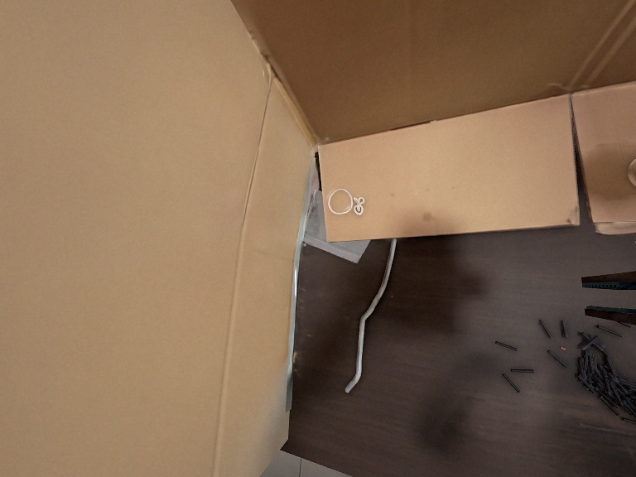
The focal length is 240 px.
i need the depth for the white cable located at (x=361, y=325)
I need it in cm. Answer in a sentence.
The white cable located at (x=361, y=325) lies at roughly 38.1 centimeters from the camera.

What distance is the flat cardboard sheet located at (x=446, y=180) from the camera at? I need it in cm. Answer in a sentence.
The flat cardboard sheet located at (x=446, y=180) appears at a camera distance of 38.0 centimeters.

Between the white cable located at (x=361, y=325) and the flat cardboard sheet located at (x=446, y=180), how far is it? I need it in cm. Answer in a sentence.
The estimated distance from the white cable located at (x=361, y=325) to the flat cardboard sheet located at (x=446, y=180) is 26.1 centimeters.

